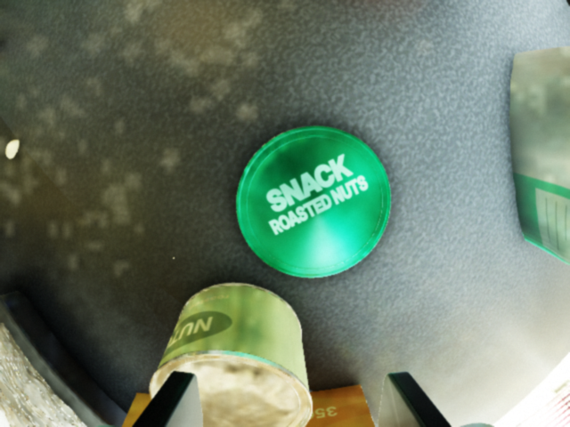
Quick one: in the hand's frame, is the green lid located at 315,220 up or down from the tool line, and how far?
Nudge it 4.9 cm up.
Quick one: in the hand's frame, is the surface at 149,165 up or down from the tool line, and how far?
Nudge it 8.0 cm up.
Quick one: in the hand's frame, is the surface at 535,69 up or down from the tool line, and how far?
Nudge it 14.5 cm up.
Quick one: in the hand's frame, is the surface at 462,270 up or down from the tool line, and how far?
Nudge it 1.1 cm up.
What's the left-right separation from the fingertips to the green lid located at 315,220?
Looks like 1.5 cm to the right.
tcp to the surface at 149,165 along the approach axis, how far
Around 8.1 cm to go.
